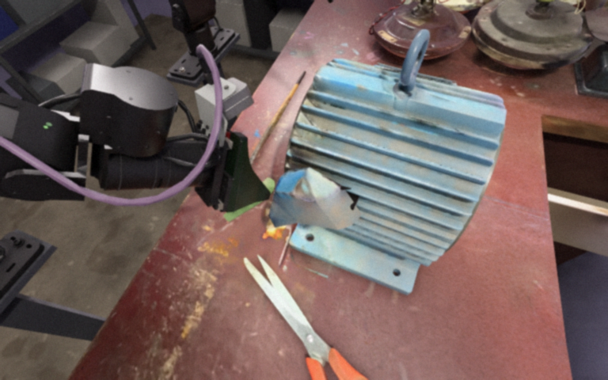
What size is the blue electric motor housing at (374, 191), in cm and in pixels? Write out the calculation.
True size ~ 26.4 cm
Edges: (343, 269), (423, 74)
Apparent size = sqrt((423 - 343)**2 + (269 - 74)**2) = 211 px
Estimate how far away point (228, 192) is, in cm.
36.4
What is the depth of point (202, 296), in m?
0.413
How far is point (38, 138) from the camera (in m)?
0.253
